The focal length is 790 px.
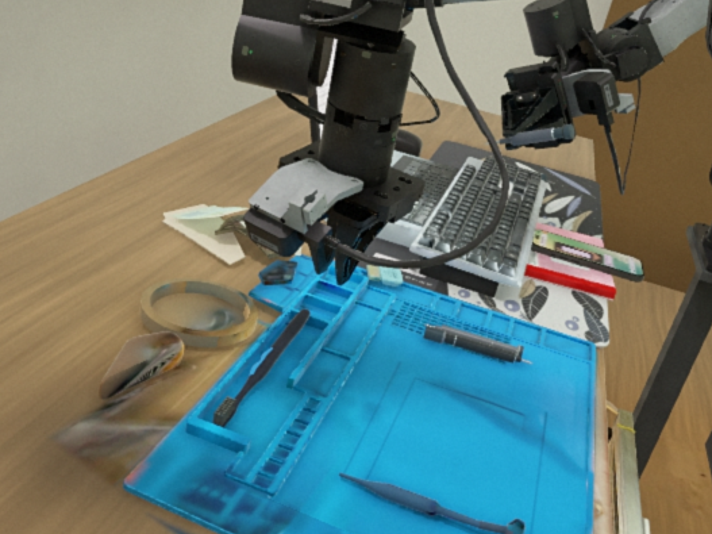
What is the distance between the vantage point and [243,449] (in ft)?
1.834

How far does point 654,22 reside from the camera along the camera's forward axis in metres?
0.994

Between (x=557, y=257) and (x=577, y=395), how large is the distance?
0.319 meters

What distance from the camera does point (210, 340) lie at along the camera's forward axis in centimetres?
67.9

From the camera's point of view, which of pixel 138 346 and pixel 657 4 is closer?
pixel 138 346

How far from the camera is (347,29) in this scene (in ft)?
1.848

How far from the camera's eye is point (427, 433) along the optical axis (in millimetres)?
638

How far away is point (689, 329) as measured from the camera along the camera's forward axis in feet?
3.997

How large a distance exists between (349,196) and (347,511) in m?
0.226

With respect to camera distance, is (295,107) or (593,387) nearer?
(295,107)

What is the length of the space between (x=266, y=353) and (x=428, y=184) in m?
0.547

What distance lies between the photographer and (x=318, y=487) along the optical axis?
0.550 m

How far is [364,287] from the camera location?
2.764 ft

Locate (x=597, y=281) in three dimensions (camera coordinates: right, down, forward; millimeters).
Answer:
(296, 18, 991)

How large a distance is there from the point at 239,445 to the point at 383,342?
232 mm

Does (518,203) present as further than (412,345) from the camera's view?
Yes

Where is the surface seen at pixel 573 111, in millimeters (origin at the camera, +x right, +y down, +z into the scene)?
(262, -188, 974)

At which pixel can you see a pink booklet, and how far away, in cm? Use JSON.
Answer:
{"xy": [560, 272], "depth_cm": 99.3}
